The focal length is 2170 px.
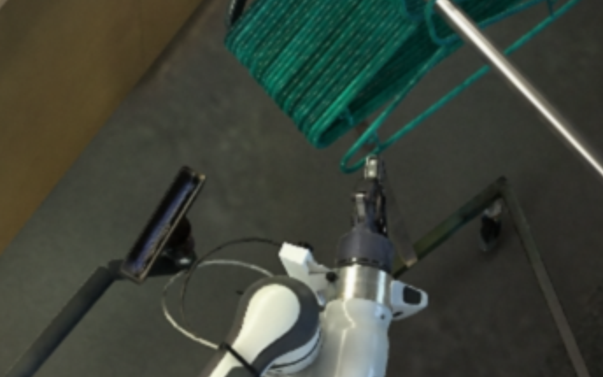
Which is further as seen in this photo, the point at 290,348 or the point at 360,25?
the point at 360,25

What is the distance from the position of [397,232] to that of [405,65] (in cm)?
115.4

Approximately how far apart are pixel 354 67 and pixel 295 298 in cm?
38.1

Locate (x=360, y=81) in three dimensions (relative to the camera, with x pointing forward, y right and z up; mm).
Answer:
(2908, 78, 143)

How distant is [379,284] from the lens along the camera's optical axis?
2.791m

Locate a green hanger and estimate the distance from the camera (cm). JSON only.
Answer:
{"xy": [432, 0], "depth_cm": 274.3}

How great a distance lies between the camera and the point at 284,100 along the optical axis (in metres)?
2.966

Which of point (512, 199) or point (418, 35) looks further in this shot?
point (512, 199)

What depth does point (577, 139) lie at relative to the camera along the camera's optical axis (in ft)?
8.614

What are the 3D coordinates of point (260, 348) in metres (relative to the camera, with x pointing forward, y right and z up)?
(2.682, -0.051, -0.197)

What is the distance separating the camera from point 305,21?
9.751ft

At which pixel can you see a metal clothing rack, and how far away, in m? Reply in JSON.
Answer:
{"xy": [561, 123], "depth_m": 2.640}

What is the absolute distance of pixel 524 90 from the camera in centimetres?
267.4

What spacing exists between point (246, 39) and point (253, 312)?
484 millimetres

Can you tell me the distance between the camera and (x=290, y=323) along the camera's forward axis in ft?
8.804

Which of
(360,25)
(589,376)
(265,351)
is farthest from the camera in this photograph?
(589,376)

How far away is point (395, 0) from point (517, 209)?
1.448 metres

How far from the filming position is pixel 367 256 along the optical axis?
280.8cm

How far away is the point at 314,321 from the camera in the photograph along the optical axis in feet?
8.861
